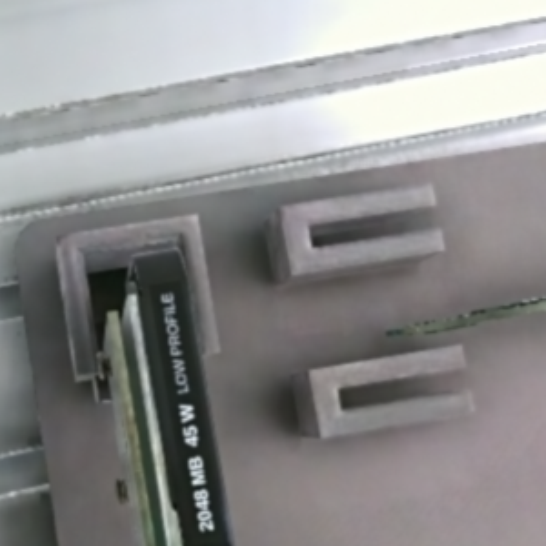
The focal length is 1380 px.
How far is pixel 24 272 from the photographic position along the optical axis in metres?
0.321

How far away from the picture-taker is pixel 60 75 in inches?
13.20

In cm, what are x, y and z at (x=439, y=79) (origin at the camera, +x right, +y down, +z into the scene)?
(4.2, -4.9, 34.9)

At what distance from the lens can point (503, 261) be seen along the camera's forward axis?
0.338 meters

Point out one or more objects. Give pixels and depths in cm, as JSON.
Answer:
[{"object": "graphics card", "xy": [186, 512], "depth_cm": 24.2}]

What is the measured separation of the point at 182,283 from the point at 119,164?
0.093 metres

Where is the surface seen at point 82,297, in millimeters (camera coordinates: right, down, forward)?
(-39, 5, 282)

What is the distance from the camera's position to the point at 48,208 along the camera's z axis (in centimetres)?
33.2

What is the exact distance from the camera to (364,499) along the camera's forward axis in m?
0.327

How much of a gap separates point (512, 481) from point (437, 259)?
2.16 inches

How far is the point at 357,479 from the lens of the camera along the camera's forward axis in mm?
327

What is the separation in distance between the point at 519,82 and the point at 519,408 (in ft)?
0.270

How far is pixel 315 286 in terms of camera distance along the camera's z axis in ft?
1.084

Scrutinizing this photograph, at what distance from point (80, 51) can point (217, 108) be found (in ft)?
0.127

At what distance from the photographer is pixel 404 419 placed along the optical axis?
305 mm
